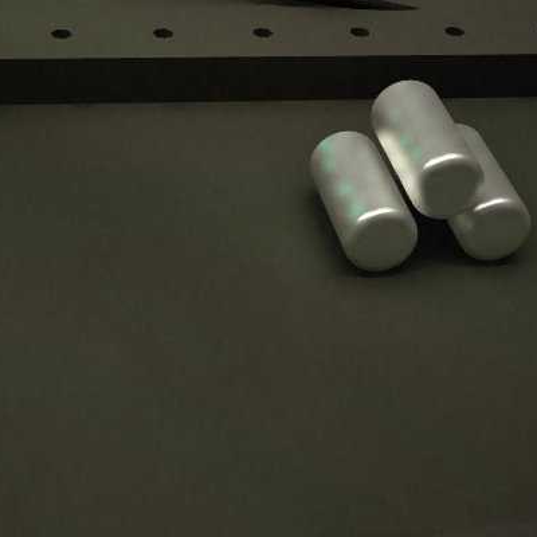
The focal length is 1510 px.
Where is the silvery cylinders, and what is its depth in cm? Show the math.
Location: (445, 152)
Edge pixels: (392, 84), (502, 257)
Size in the image = sqrt((502 - 392)**2 + (257 - 84)**2) = 205 px
Actual size ~ 4.5 cm
Depth = focal length * actual size / size in the image = 1510 * 4.5 / 205 = 33.1 cm
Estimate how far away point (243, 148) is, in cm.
36.1
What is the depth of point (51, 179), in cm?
34.3
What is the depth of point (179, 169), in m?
0.350
